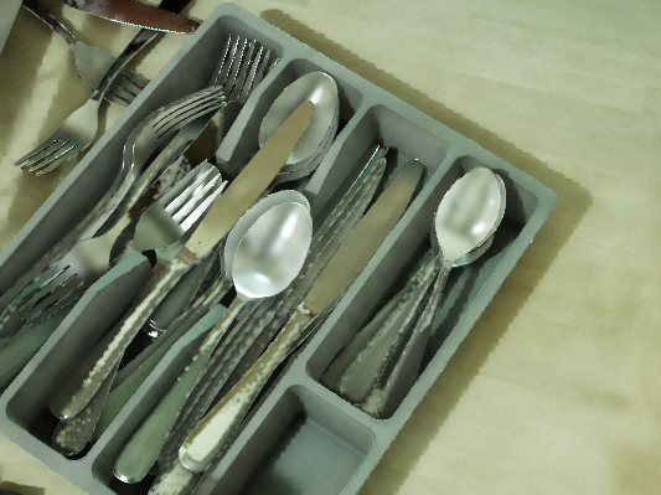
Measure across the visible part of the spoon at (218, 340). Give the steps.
True size ~ 19.5 cm
Edge pixels: (133, 483), (301, 203)
Apparent size = sqrt((301 - 133)**2 + (483 - 203)**2) = 327 px
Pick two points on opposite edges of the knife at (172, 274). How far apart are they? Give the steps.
True size ~ 25.0 cm
Edge pixels: (55, 415), (314, 104)
Apparent size = sqrt((314 - 55)**2 + (415 - 104)**2) = 405 px
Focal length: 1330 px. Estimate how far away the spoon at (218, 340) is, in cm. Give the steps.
Depth = focal length * true size / apparent size = 1330 * 19.5 / 327 = 79.3 cm
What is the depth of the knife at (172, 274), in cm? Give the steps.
Depth = focal length * true size / apparent size = 1330 * 25.0 / 405 = 82.1 cm
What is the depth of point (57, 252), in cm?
81.5
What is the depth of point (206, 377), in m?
0.79
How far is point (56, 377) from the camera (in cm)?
78.7
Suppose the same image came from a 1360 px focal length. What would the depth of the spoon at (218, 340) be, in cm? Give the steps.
Depth = focal length * true size / apparent size = 1360 * 19.5 / 327 = 81.1 cm
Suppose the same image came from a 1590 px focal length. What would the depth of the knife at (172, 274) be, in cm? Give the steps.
Depth = focal length * true size / apparent size = 1590 * 25.0 / 405 = 98.1 cm
